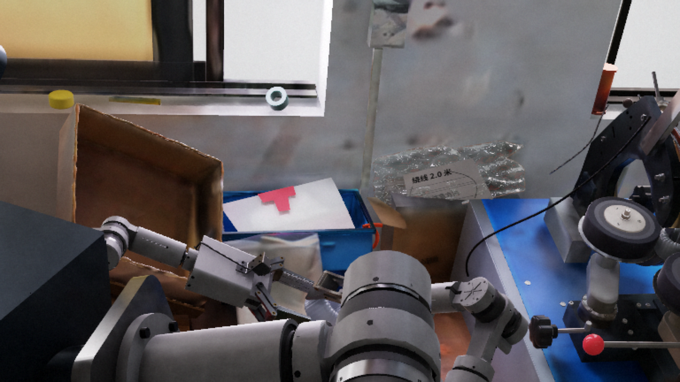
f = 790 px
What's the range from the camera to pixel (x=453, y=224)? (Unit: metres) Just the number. 1.89
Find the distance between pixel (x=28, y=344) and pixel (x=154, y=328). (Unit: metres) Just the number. 0.09
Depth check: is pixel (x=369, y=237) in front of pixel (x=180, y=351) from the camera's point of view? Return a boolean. False
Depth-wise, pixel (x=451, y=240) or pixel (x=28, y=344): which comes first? pixel (x=28, y=344)
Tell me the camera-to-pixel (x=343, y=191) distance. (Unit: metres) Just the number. 1.90
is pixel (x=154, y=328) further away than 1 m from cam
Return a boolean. False
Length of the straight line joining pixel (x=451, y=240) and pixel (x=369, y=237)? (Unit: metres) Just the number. 0.26
